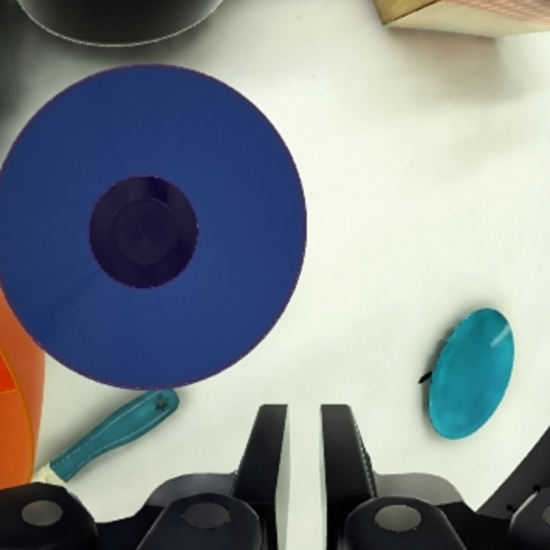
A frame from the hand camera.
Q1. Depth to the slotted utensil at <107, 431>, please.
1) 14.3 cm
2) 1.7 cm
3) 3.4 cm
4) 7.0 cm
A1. 1)

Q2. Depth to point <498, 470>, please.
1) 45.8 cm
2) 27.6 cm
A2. 2)

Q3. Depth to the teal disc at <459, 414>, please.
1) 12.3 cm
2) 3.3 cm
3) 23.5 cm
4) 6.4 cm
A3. 3)

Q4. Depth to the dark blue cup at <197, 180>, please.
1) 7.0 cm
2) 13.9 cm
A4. 2)

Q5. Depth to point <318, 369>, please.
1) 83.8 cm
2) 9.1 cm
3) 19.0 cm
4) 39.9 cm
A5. 3)

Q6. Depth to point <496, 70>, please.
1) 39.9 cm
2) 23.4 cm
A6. 2)

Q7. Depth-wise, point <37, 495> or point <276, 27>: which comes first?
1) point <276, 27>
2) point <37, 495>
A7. 2)

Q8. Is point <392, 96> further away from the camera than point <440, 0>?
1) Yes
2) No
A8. 1)

